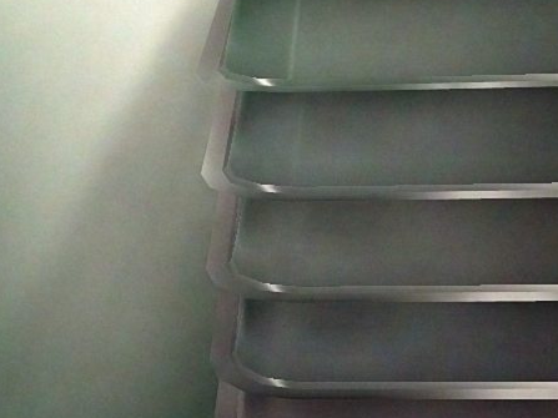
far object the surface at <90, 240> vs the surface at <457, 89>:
The surface at <90, 240>.
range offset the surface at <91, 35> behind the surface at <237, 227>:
0.268 m.
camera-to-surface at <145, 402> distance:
0.170 m.
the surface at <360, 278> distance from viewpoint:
0.136 m.
